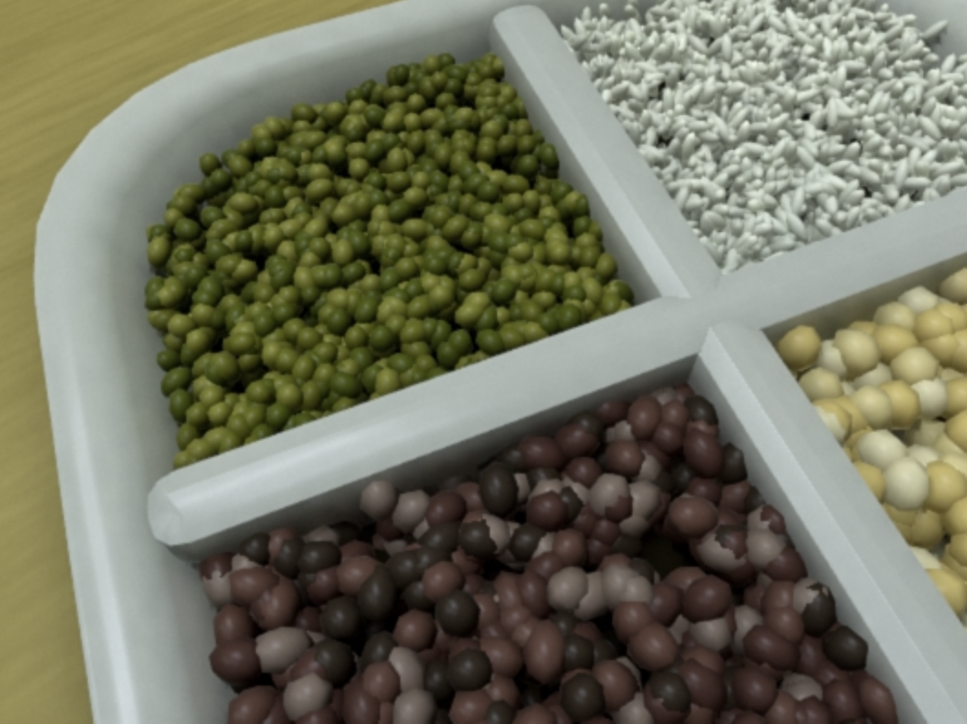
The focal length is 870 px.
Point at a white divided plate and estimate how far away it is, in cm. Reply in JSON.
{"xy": [83, 306], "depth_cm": 11.8}
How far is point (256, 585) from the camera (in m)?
0.10
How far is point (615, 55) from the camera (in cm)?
15.7
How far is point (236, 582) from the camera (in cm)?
10.0
